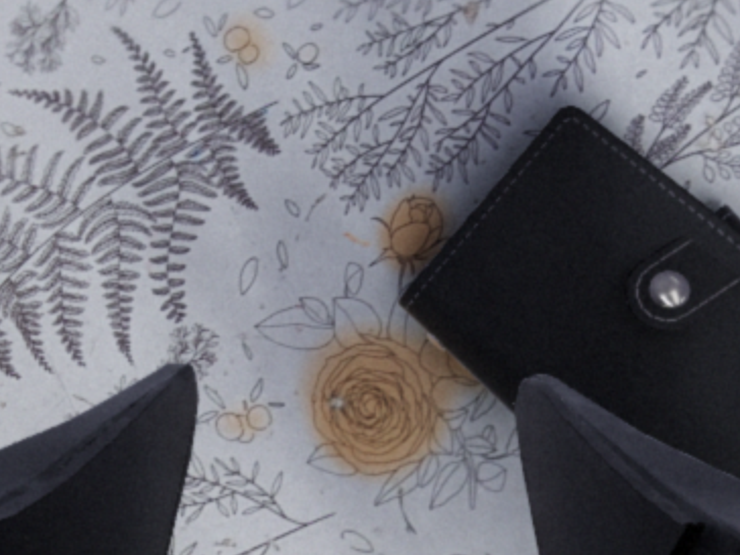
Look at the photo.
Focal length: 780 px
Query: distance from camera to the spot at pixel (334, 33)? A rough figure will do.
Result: approximately 24 centimeters
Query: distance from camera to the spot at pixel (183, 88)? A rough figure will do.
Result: approximately 25 centimeters
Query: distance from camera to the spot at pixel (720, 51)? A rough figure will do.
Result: approximately 22 centimeters
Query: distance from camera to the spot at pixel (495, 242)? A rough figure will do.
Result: approximately 22 centimeters
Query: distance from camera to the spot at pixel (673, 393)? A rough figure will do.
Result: approximately 21 centimeters
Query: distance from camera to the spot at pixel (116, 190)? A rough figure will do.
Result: approximately 26 centimeters
